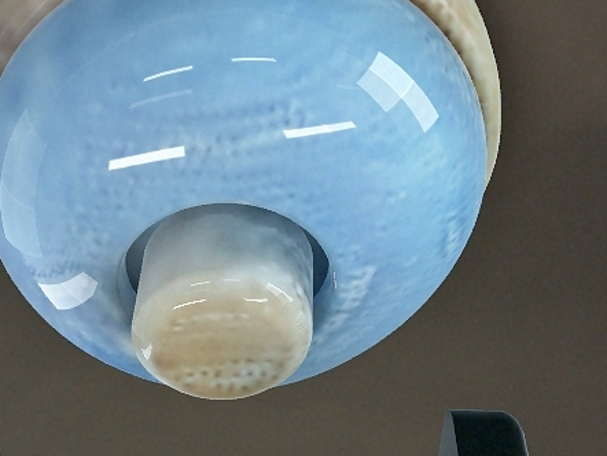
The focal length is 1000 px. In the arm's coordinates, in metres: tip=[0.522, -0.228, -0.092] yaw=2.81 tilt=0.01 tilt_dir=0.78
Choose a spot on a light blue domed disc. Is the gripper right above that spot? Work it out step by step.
Light blue domed disc: pixel (203, 162)
Spot straight below the gripper: (223, 385)
Gap right in the picture ≈ -0.001 m
Gap up in the picture ≈ 0.022 m
Picture right, in the arm's axes = (cos(yaw), sin(yaw)) = (cos(2.81), sin(2.81)) = (-0.946, 0.326)
Picture up, in the arm's axes = (-sin(yaw), cos(yaw)) = (-0.326, -0.946)
Move = gap right * picture right + gap up * picture up = -0.001 * (-0.946, 0.326) + 0.022 * (-0.326, -0.946) = (-0.006, -0.021) m
New position = tip + move = (0.522, -0.228) + (-0.006, -0.021) = (0.516, -0.249) m
Distance to move = sqrt((-0.006)^2 + (-0.021)^2) = 0.022 m
Lined up (within 0.02 m)? 0.022 >= 0.02, so no
